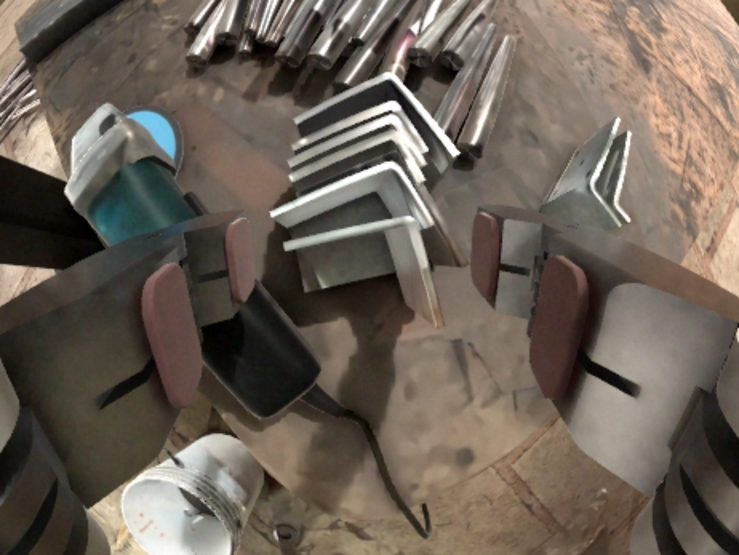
camera-to-steel angle bracket at (x=371, y=247) distance: 0.25 m.
depth reading for the spot at pixel (x=282, y=21): 0.25 m.
Euclidean distance the spot at pixel (x=229, y=514) to the steel angle bracket at (x=371, y=247): 0.76 m.
more distant: the white plastic bucket at (x=203, y=480) or the spot at pixel (x=79, y=107): The white plastic bucket at (x=203, y=480).
the spot at pixel (x=643, y=229) depth (from camera): 0.27 m.
